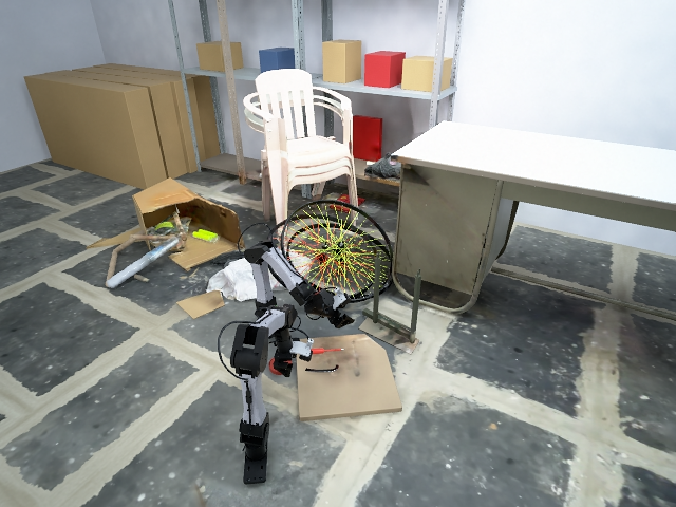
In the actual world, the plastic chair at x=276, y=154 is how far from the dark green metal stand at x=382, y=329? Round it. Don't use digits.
One hundred nine centimetres

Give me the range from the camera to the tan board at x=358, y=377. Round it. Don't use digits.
One hundred seventy-three centimetres

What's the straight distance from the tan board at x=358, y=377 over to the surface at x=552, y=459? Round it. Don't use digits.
Seventy centimetres

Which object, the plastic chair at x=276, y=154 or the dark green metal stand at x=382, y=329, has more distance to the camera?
The plastic chair

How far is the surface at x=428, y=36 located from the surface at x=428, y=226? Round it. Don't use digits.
One hundred forty-three centimetres

